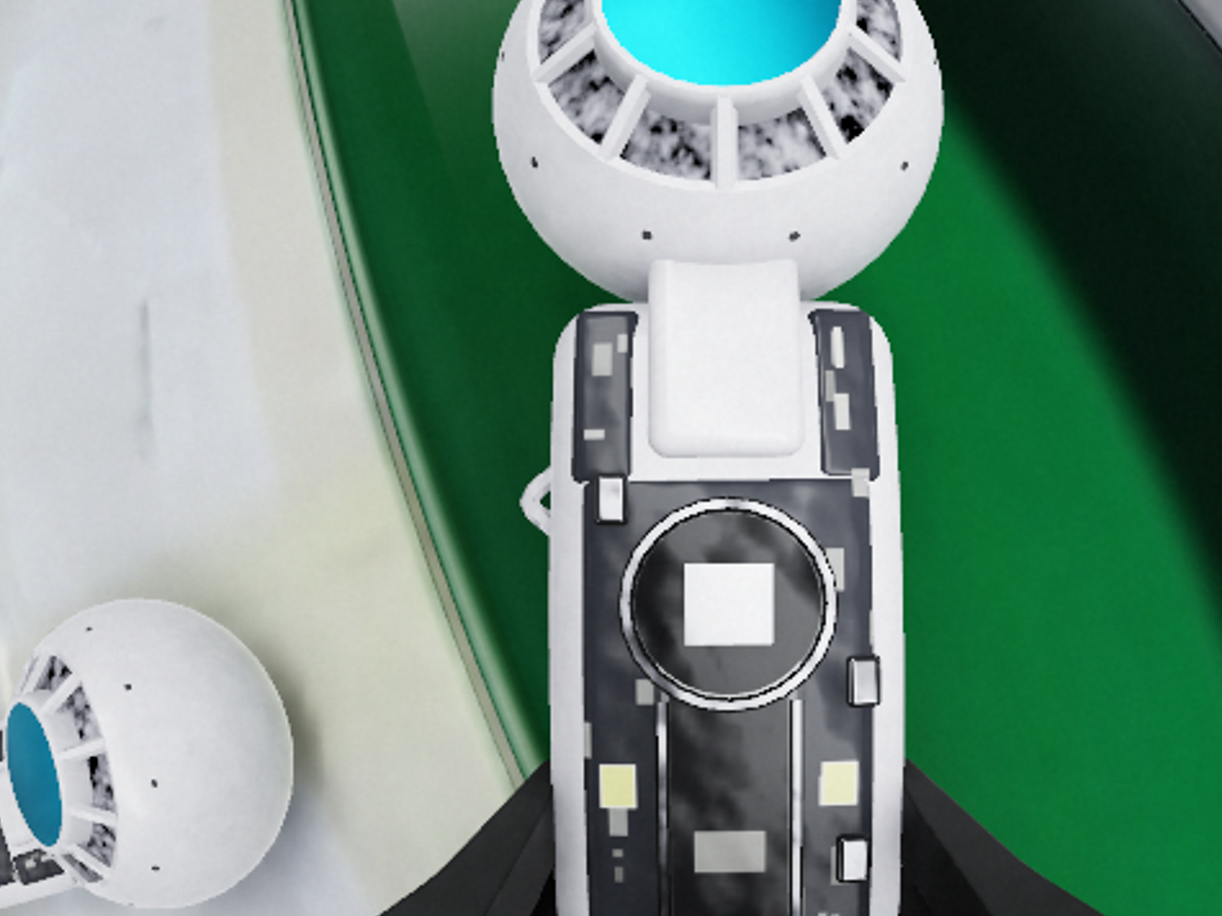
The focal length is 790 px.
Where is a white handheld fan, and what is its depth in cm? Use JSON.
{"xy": [734, 171], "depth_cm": 8.3}
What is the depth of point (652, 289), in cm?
9.4
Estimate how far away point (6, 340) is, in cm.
18.9
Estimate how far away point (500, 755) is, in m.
0.167
